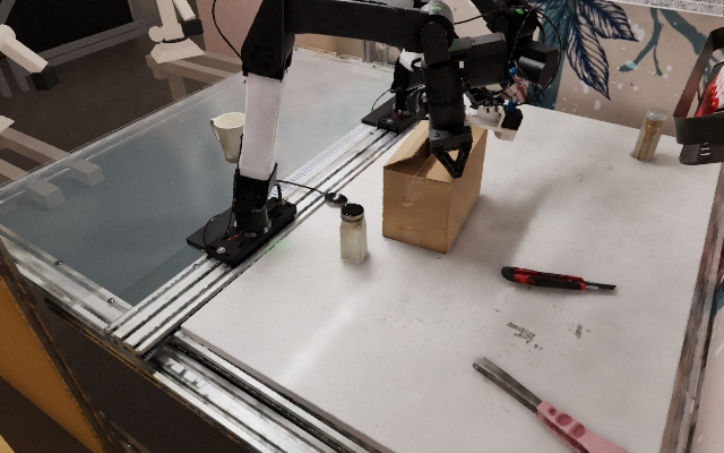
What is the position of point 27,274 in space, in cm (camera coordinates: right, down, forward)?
(-62.2, 8.9, 97.9)

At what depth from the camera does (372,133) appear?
4.514ft

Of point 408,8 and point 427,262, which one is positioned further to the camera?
point 427,262

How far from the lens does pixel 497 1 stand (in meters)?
1.014

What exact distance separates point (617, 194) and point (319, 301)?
2.289 ft

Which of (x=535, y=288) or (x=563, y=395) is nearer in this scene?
(x=563, y=395)

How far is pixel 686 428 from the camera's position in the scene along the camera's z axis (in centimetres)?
72.4

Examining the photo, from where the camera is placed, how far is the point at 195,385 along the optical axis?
835 millimetres

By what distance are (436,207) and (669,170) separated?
25.31 inches

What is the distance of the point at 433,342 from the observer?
83.1 centimetres

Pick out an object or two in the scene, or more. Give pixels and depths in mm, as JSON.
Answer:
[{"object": "jar", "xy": [647, 134], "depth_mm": 1200}, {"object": "long black spoon", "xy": [336, 196], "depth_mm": 1148}, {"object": "black basket", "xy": [683, 128], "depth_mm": 608}]

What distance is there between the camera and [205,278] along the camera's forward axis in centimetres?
96.1

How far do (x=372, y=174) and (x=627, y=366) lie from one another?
66.1 centimetres

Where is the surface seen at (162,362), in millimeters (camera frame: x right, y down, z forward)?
(-330, 226, 871)

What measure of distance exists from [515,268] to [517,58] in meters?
0.431

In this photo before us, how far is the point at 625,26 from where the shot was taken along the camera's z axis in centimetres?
132.6

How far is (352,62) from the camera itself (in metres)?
1.781

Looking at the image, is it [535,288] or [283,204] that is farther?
[283,204]
